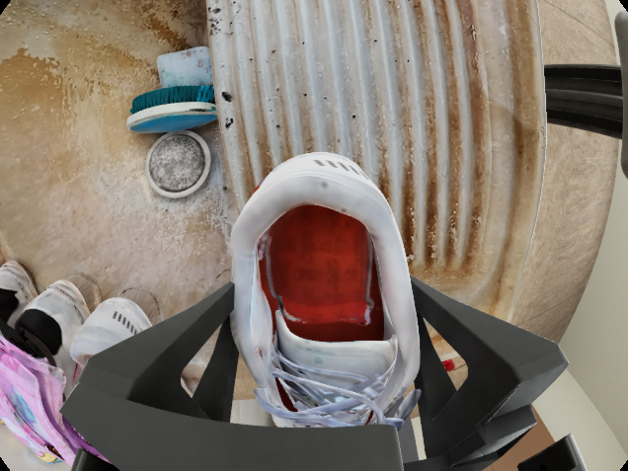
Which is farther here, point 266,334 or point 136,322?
point 136,322

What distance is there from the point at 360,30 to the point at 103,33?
335 mm

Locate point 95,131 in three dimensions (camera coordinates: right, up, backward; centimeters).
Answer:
(-30.6, 14.5, -26.2)

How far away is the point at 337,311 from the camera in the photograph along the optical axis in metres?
0.132

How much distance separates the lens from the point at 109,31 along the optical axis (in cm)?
20.0

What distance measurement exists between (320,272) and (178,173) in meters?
0.282

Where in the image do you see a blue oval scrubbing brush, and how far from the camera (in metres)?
(147,114), 0.259 metres

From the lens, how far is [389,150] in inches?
7.90

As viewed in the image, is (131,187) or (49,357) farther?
(131,187)

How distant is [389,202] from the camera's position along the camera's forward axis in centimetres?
22.0

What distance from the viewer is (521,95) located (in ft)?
0.468

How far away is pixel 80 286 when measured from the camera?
21.2 centimetres

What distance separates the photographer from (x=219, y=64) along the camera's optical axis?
0.651ft

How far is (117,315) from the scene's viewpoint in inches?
6.60

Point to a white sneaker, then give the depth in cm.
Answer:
(340,299), 13.1 cm

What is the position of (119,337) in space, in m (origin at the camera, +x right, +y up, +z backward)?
(-0.149, -0.078, -0.155)

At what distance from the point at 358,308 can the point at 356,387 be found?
0.044 metres

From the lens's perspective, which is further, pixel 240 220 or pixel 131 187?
pixel 131 187

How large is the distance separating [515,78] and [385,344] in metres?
0.212
